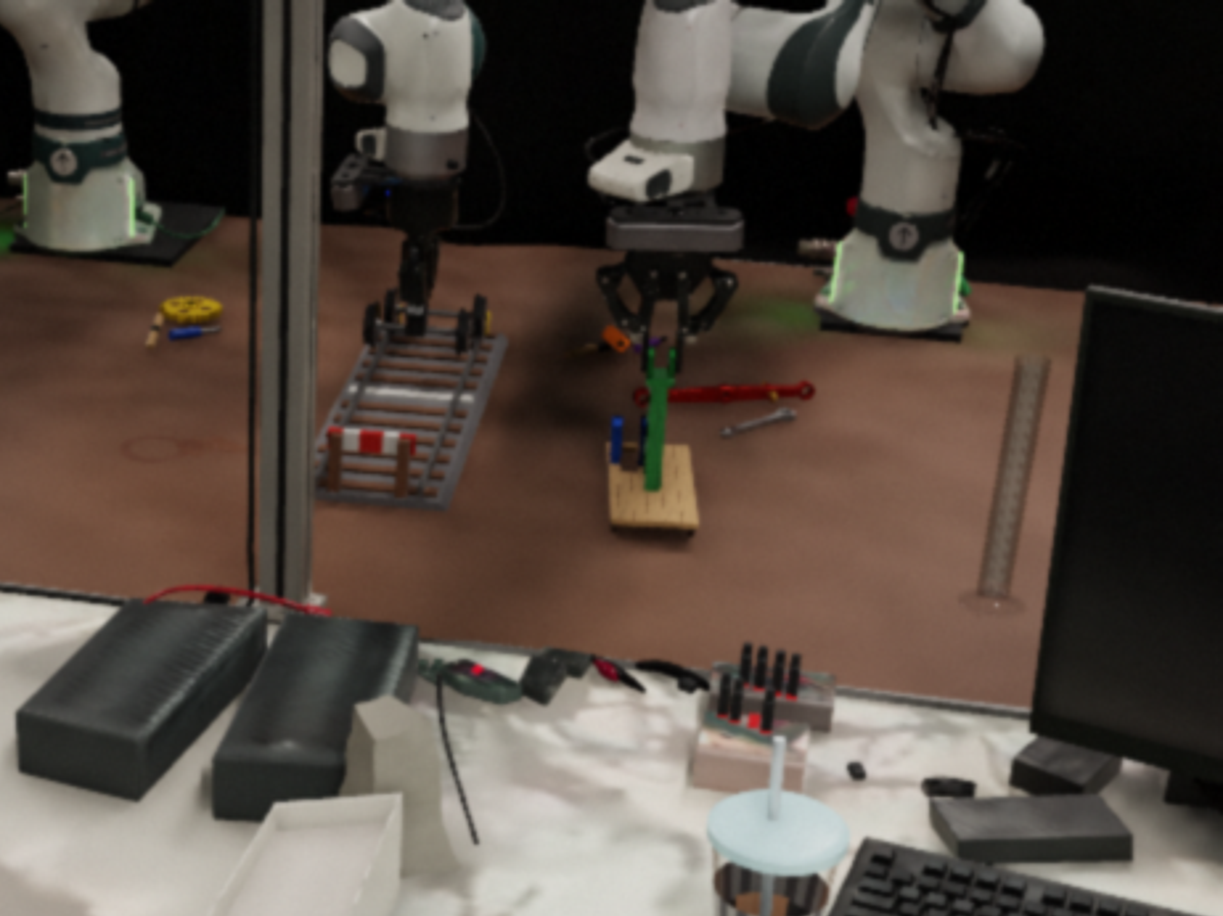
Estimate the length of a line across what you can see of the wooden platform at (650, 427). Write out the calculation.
Physical span ≈ 15.5 cm
Edge pixels: (648, 370), (654, 526)
Apparent span = √((654 − 648)² + (526 − 370)²) = 156 px
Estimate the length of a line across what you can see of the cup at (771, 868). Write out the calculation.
Physical span ≈ 8.0 cm
Edge pixels: (712, 868), (835, 868)
Apparent span = 835 − 712 = 123 px
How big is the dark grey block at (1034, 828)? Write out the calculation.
Physical span ≈ 14.4 cm
Edge pixels: (931, 828), (1127, 828)
Apparent span = 1127 − 931 = 196 px
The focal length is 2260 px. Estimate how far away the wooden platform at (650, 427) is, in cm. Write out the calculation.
Depth = focal length × physical span / apparent span = 2260 × 15.5 / 156 = 224.6 cm
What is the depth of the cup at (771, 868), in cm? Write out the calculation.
Depth = focal length × physical span / apparent span = 2260 × 8.0 / 123 = 147.0 cm
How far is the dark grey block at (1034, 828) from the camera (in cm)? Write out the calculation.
Depth = focal length × physical span / apparent span = 2260 × 14.4 / 196 = 166.0 cm
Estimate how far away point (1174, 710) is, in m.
1.53
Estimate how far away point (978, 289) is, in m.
2.92
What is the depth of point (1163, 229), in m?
2.86
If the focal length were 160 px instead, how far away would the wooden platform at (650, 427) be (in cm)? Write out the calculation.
Depth = focal length × physical span / apparent span = 160 × 15.5 / 156 = 15.9 cm
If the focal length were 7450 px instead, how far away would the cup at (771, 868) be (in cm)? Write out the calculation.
Depth = focal length × physical span / apparent span = 7450 × 8.0 / 123 = 484.6 cm
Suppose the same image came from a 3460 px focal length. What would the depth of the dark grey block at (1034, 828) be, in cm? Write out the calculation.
Depth = focal length × physical span / apparent span = 3460 × 14.4 / 196 = 254.2 cm
